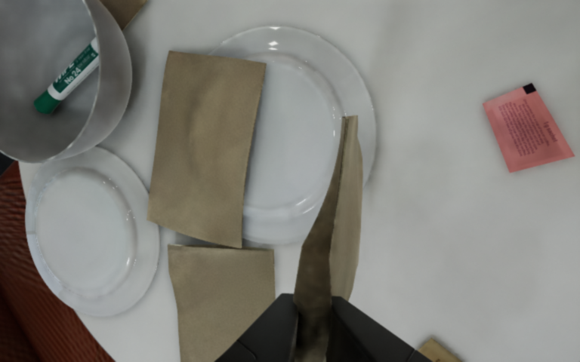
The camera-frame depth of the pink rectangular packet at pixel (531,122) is 263mm.
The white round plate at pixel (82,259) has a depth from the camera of 405mm.
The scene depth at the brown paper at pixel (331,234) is 104mm.
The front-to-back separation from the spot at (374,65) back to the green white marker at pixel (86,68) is 65mm.
